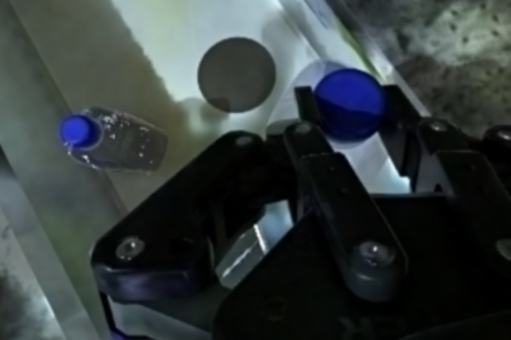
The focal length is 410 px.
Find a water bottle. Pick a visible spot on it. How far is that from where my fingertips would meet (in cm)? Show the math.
Where the fingertips would meet: pixel (344, 107), depth ~ 17.3 cm
Water bottle: pixel (125, 140), depth ~ 41.7 cm
Forward = object depth - fingertip depth = 41.7 - 17.3 = 24.4 cm
Right of the fingertips ~ -18.7 cm
Down from the fingertips ~ 3.0 cm
Straight-line distance = sqrt(forward**2 + right**2 + down**2) = sqrt(24.4**2 + (-18.7)**2 + 3.0**2) = 30.9 cm
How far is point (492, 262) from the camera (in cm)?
7.2
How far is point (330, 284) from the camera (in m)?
0.075
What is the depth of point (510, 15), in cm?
33.5
